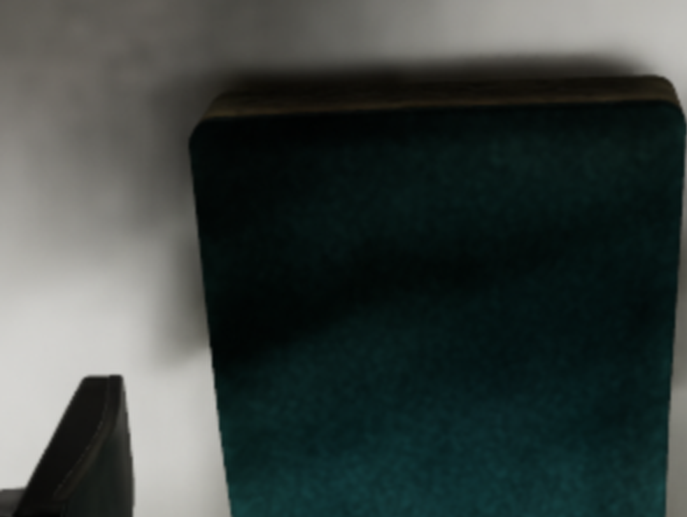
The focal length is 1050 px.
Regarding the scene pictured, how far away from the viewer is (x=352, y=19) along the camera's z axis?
6.20 inches

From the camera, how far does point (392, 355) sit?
0.157 m

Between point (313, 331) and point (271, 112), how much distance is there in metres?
0.033

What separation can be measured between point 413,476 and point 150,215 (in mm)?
59

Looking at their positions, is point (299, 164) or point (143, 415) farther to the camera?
point (143, 415)

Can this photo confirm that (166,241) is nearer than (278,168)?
No

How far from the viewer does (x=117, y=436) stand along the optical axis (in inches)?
5.55

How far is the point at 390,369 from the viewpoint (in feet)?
0.516

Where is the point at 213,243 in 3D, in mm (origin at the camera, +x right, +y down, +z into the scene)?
(-19, -2, 151)

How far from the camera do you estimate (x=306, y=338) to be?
6.14 inches

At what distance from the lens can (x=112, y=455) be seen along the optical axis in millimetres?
139

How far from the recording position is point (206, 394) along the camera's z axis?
0.594 ft

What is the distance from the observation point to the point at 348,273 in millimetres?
152

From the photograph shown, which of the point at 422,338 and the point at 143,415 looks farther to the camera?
the point at 143,415

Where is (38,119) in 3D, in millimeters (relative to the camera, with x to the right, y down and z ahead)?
(-47, -22, 163)

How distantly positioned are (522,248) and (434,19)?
0.037m
